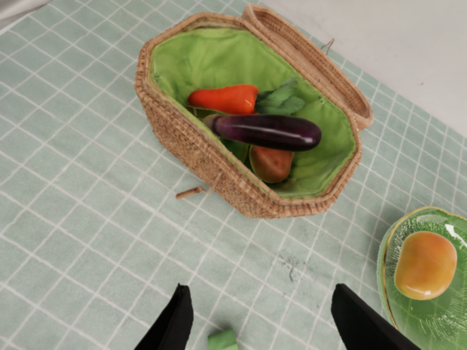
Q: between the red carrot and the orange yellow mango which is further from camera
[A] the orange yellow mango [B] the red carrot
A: A
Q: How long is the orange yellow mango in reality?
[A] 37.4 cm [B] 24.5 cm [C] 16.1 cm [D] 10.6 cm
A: D
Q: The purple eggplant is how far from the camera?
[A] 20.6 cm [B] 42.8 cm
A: A
